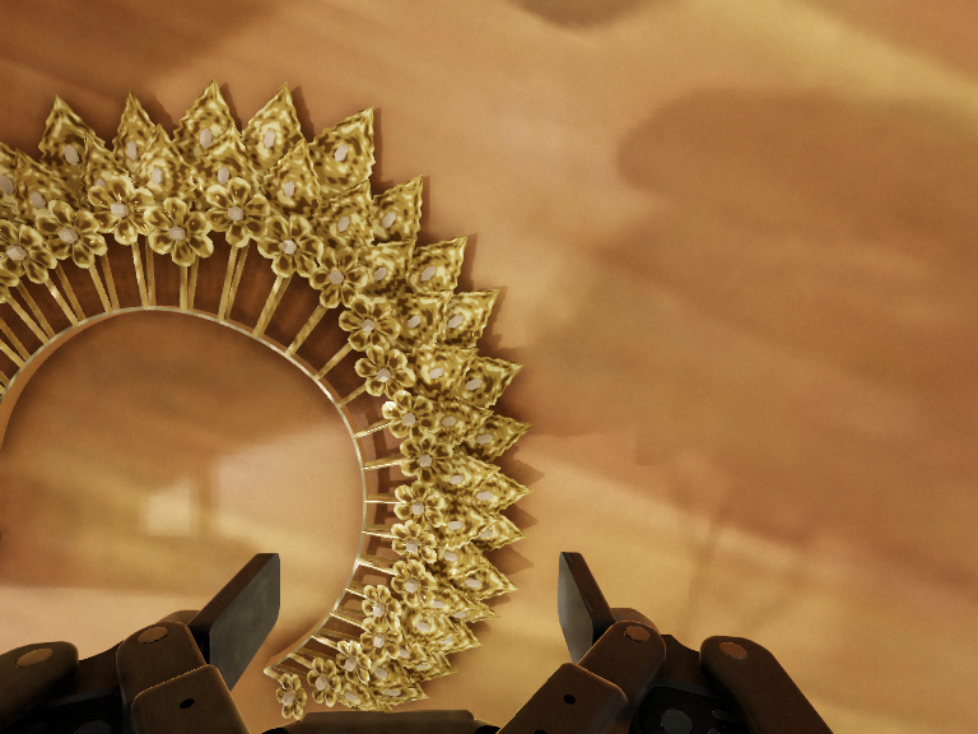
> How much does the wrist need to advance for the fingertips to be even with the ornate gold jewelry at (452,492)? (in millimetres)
50 millimetres.
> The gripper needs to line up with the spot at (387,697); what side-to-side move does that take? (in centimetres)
Left 2.6 centimetres.
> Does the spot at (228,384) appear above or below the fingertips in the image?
Above.
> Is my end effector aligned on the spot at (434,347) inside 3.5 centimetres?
No.
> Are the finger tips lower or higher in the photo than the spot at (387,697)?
Higher.
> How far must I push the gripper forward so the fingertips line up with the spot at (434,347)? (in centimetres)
4.2 centimetres.
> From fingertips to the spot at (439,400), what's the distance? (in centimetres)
6.8 centimetres.
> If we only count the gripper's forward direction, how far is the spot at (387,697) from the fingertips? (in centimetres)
6.7 centimetres.
